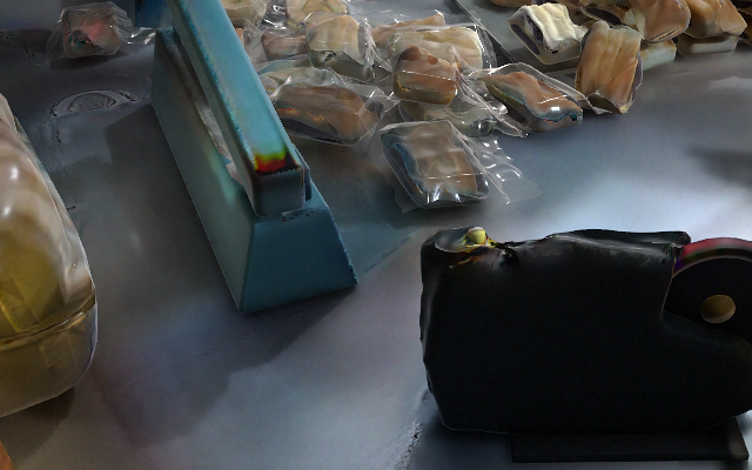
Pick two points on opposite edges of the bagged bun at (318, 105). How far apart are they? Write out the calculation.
Actual span ≈ 11.2 cm
Opposite edges: (270, 94), (380, 120)
Apparent span = √((380 - 270)² + (120 - 94)²) = 113 px
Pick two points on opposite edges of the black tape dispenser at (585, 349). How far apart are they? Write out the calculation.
Actual span ≈ 15.4 cm
Opposite edges: (585, 229), (585, 462)
Apparent span = 462 - 229 = 233 px
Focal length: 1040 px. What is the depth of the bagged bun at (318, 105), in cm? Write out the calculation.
Depth = focal length × actual span / apparent span = 1040 × 11.2 / 113 = 103.1 cm
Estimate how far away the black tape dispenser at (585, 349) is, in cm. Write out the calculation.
Depth = focal length × actual span / apparent span = 1040 × 15.4 / 233 = 68.7 cm
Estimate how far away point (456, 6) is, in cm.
134.0
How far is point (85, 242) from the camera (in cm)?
92.7
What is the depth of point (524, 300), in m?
0.631
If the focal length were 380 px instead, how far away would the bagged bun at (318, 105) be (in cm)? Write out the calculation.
Depth = focal length × actual span / apparent span = 380 × 11.2 / 113 = 37.7 cm
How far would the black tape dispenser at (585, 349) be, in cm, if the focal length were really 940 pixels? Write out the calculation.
Depth = focal length × actual span / apparent span = 940 × 15.4 / 233 = 62.1 cm
